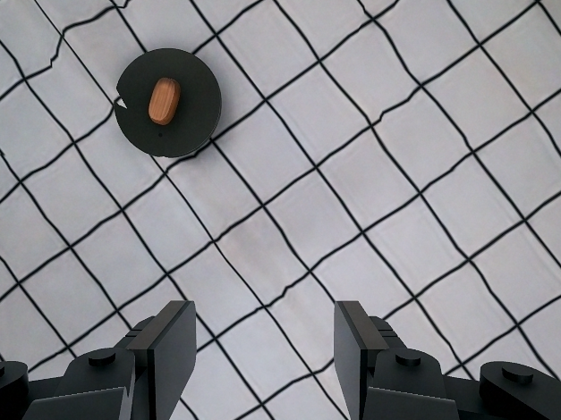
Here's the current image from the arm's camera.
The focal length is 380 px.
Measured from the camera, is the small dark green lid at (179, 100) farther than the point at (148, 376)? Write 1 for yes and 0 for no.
1
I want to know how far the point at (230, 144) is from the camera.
22 cm
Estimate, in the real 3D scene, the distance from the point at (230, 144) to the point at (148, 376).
16 cm
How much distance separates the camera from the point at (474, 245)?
22 cm
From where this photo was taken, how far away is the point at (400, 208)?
22 cm
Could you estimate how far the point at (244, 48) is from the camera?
22 cm
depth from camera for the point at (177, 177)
21 cm
